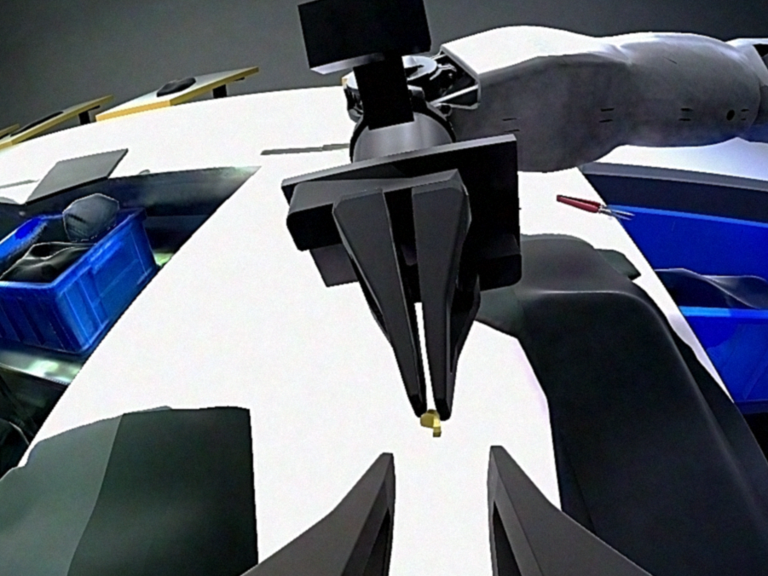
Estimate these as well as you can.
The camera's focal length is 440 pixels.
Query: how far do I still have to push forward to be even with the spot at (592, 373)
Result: 6.2 in
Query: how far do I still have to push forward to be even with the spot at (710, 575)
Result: 0.4 in
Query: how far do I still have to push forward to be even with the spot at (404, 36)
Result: 2.6 in
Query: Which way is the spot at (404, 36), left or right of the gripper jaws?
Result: left
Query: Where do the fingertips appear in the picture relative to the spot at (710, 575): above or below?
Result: above
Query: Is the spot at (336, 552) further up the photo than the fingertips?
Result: no
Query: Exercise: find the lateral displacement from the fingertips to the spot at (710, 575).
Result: right 5.4 in
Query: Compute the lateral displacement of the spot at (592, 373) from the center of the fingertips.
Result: right 4.1 in
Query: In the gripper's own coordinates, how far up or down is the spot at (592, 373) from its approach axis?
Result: down 3.0 in
